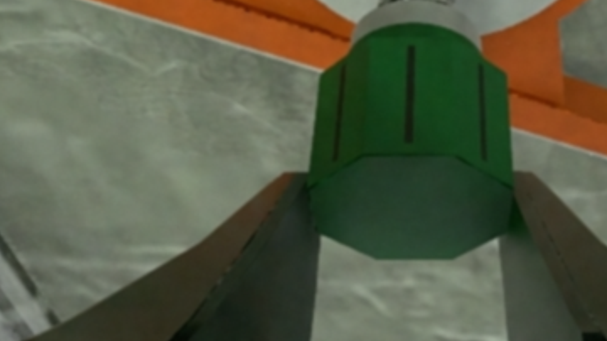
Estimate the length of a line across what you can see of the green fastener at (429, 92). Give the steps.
Real span: about 3.0 cm
Endpoints: (316, 92), (507, 92)
Span in pixels = 507 - 316 = 191 px
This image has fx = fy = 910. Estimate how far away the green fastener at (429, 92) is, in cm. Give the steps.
Depth = focal length * real span / span in pixels = 910 * 3.0 / 191 = 14.3 cm
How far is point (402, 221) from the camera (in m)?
0.138
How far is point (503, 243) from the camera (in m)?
0.145
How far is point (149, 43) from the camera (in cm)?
29.4
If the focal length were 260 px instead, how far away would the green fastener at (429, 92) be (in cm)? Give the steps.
Depth = focal length * real span / span in pixels = 260 * 3.0 / 191 = 4.1 cm
